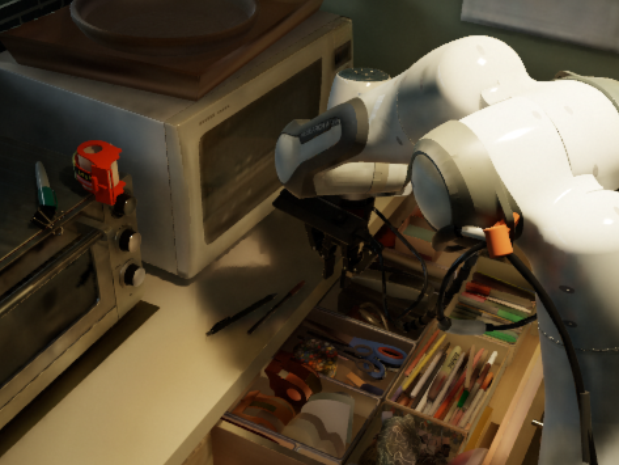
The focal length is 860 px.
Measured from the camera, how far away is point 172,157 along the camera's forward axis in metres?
1.27

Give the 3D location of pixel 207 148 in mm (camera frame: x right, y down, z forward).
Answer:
(-153, -126, 1305)

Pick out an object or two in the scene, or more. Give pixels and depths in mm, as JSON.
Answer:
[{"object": "black pen", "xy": [244, 312], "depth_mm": 1350}]

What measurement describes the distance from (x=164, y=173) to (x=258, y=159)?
20.0 cm

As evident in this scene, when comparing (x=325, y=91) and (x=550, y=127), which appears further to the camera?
(x=325, y=91)

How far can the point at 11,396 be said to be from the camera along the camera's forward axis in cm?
112.1

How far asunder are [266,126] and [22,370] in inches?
21.75

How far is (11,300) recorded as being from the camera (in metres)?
1.01

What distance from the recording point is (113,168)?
1.17 meters

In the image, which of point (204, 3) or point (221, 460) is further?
point (204, 3)

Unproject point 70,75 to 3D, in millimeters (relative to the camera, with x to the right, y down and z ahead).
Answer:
(-372, -244, 1360)

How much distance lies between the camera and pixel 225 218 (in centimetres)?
141.5

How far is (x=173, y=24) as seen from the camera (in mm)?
1514

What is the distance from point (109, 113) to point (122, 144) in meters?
0.05

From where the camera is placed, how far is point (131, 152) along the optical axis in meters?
1.31

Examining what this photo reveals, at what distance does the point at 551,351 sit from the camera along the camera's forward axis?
2.318ft

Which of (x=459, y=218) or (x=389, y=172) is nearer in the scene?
(x=459, y=218)

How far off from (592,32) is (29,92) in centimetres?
95.2
